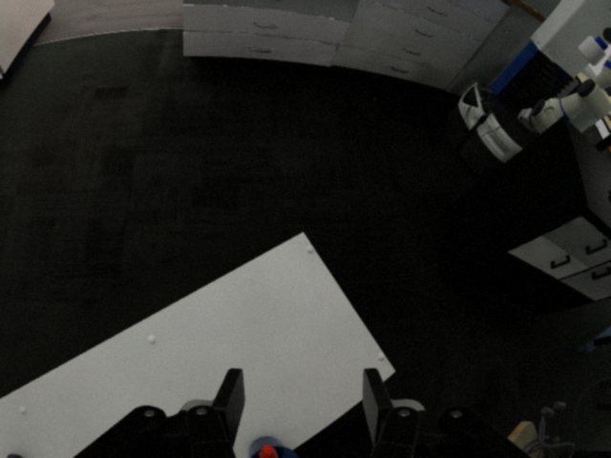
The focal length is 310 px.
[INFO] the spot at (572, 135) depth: 727 millimetres
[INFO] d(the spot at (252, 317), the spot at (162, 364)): 162 millimetres
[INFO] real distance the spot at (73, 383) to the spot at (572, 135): 1417 millimetres
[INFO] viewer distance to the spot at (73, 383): 350 millimetres
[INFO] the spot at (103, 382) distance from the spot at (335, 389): 371 millimetres
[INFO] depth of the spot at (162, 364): 406 millimetres
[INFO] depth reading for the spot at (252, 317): 469 millimetres
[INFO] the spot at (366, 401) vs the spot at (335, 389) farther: the spot at (335, 389)
